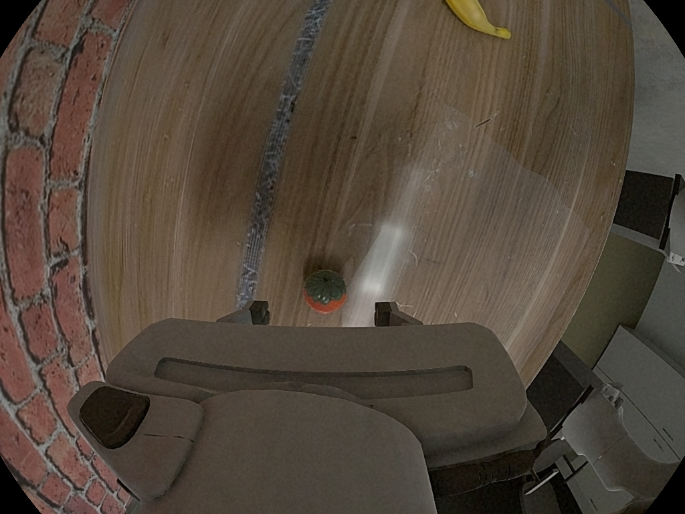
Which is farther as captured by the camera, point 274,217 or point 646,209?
point 646,209

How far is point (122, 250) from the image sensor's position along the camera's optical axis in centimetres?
27.5

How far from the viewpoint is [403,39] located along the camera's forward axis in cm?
20.8

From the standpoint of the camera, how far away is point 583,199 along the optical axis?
0.26 m

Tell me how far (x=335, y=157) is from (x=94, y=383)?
249 mm

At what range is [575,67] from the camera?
20.0cm

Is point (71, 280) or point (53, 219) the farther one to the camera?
point (71, 280)

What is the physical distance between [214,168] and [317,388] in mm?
247

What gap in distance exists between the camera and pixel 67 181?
0.21 m

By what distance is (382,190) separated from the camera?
0.26 meters

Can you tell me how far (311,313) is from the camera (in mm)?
301

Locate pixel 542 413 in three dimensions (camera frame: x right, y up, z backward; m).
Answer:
(0.503, -0.394, -0.477)

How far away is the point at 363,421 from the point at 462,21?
349 millimetres

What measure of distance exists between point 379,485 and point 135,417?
0.229ft

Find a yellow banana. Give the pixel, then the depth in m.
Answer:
(467, 11), 0.173 m

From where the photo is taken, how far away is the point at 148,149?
0.781 ft

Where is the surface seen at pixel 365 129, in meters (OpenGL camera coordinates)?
(0.022, 0.121, -0.240)

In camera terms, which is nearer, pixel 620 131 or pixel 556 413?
pixel 620 131
